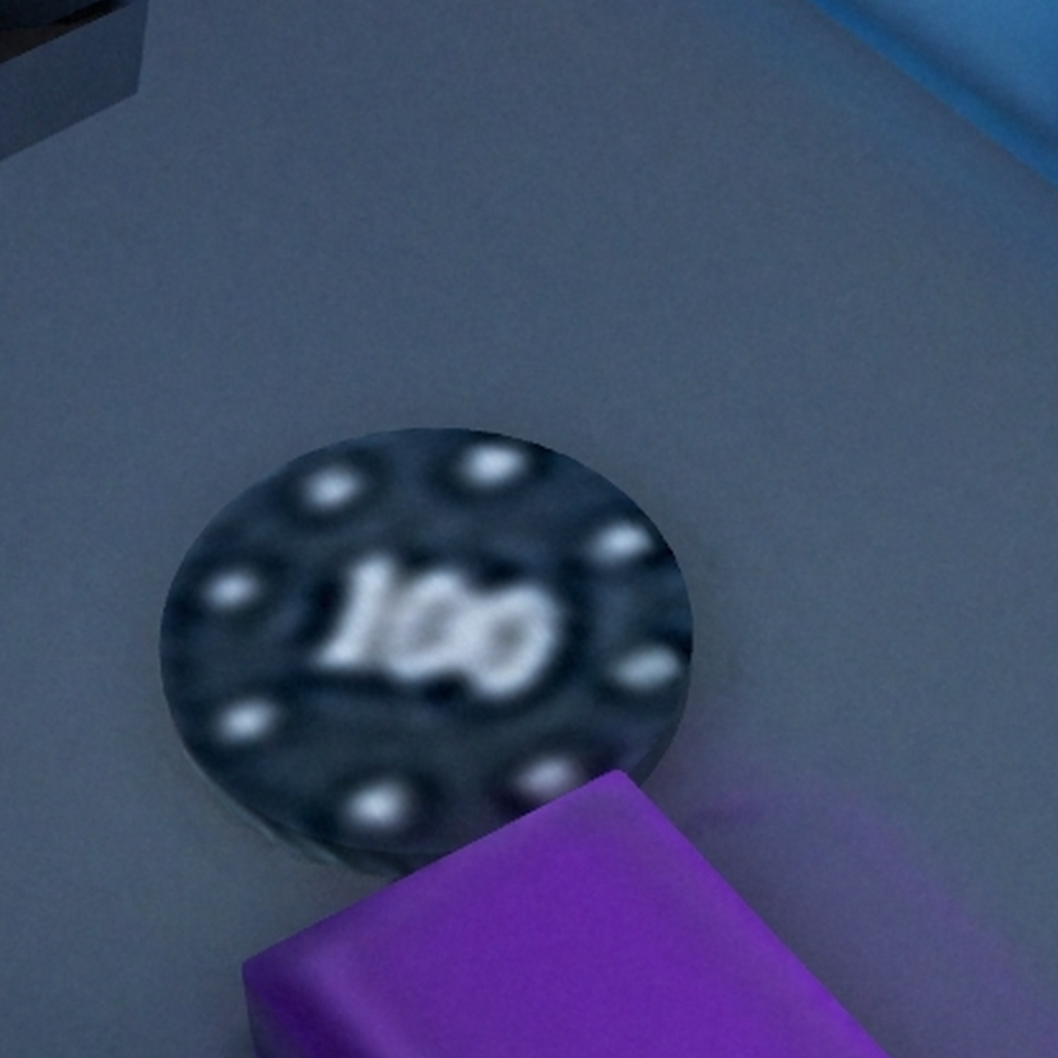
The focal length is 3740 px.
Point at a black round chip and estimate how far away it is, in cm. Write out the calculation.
Position in the image: (460, 689)
Endpoints: (176, 734), (667, 545)
Size in the image = sqrt((667 - 176)^2 + (734 - 545)^2) = 526 px
Actual size ≈ 3.9 cm
Depth = focal length * actual size / size in the image = 3740 * 3.9 / 526 = 27.7 cm
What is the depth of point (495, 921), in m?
0.249
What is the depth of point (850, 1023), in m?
0.244
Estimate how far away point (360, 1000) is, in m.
0.247
